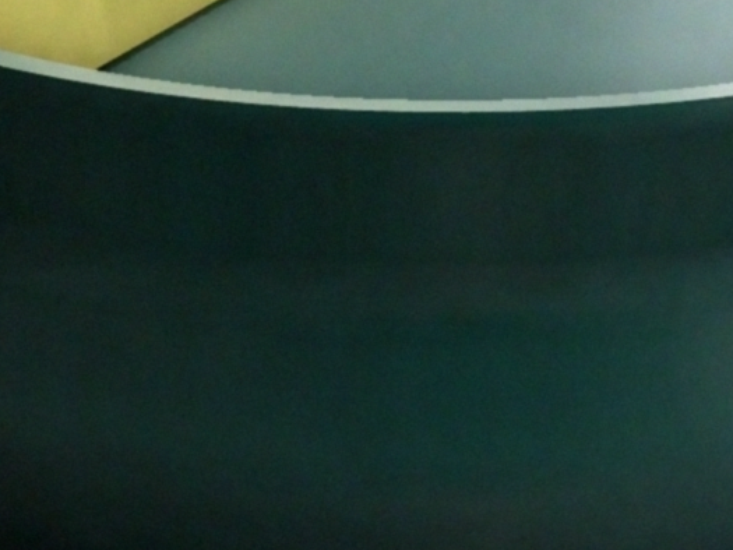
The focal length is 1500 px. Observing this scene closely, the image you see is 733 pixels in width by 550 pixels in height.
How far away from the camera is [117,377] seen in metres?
0.050

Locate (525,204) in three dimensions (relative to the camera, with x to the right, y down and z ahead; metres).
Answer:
(0.005, -0.002, 0.047)

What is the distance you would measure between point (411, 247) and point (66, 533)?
0.015 metres

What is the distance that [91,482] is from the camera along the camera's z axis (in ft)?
0.165

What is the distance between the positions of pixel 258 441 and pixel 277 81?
0.017 m

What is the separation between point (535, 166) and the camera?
46 mm

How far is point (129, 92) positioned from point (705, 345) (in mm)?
20

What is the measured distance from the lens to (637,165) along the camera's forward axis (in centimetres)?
4.6

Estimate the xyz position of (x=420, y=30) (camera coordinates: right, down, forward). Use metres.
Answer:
(0.002, -0.010, 0.063)

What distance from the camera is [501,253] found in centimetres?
4.8

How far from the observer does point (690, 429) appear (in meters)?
0.048

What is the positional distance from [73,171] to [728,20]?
0.098 ft

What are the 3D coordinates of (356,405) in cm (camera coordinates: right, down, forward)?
(0.0, 0.4, 4.8)

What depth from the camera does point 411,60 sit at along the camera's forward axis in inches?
2.41

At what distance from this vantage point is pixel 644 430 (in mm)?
48

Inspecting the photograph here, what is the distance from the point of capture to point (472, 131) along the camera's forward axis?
0.046 meters

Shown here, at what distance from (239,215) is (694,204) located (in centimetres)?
1.5

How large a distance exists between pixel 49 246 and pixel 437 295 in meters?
0.013
